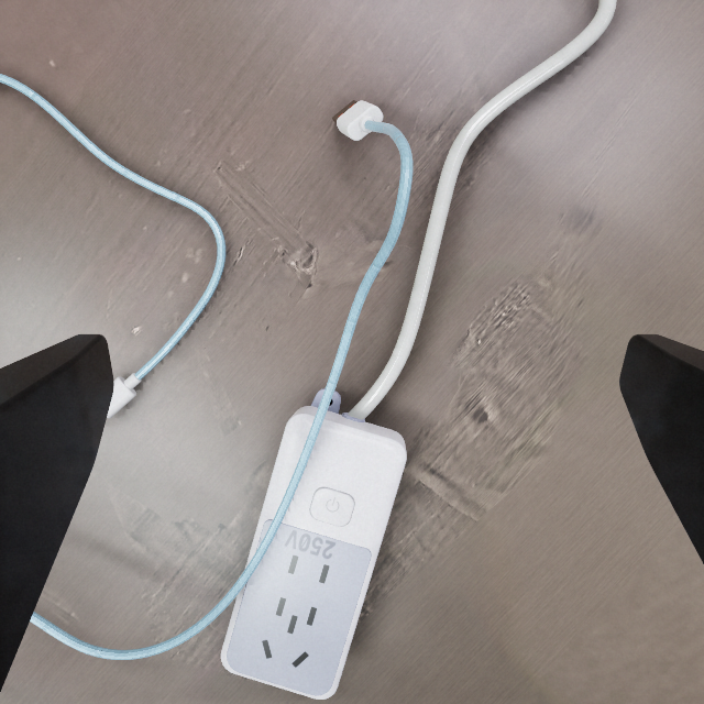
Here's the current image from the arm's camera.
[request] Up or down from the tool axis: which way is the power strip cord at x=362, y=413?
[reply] Down.
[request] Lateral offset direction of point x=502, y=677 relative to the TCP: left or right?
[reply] Right.
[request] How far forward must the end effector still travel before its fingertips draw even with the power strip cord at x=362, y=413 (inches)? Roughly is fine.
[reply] 5 inches.
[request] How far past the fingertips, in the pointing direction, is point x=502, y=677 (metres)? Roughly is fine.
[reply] 0.09 metres.
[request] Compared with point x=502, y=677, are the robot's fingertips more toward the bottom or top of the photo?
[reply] The robot's fingertips are nearer the top of the photo than point x=502, y=677.
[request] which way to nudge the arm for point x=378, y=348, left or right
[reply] Right.
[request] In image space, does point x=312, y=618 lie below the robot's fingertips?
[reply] Yes.
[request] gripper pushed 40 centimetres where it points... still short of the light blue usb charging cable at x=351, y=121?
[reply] No.
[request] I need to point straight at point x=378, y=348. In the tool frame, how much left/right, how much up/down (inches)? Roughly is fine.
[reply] 1 inch right, then 3 inches down.
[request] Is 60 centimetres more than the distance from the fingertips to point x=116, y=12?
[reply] Yes.
